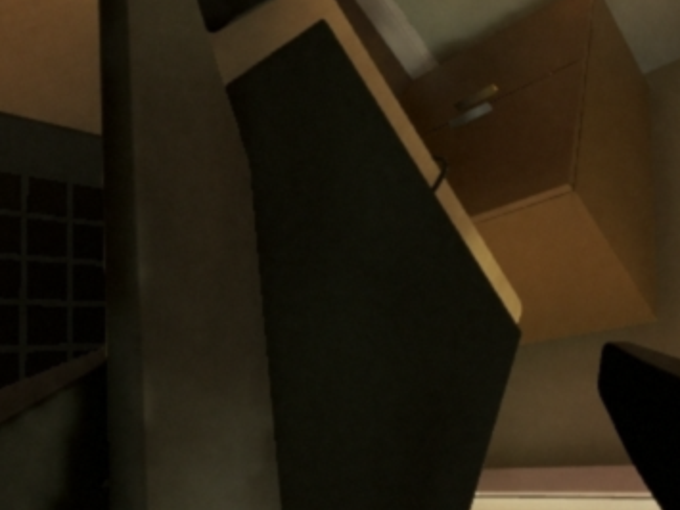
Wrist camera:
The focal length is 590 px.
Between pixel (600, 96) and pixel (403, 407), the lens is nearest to pixel (403, 407).
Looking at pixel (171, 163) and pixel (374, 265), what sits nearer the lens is pixel (171, 163).
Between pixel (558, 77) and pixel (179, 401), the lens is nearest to pixel (179, 401).
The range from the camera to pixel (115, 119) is 100 millimetres.
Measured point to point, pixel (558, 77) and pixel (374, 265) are 1356 millimetres apart.
